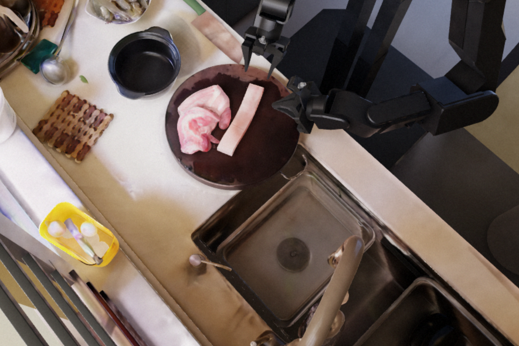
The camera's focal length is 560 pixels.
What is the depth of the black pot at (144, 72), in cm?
140.4
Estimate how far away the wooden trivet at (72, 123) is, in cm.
141.5
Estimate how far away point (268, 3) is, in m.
1.241
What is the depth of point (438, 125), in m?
1.195
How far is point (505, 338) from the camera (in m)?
1.217
